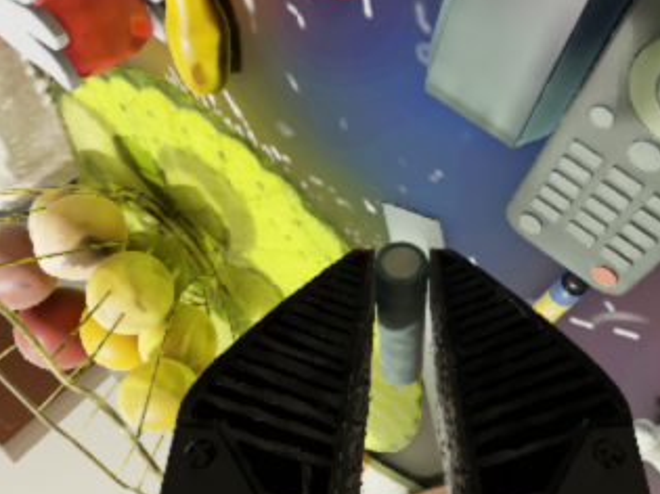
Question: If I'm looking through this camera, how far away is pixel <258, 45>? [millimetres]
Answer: about 293 mm

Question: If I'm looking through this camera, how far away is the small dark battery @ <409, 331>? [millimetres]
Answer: about 143 mm

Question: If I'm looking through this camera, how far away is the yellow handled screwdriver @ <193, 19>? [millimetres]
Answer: about 281 mm

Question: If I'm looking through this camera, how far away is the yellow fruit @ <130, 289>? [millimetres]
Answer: about 399 mm

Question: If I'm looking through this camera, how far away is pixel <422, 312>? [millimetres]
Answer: about 141 mm

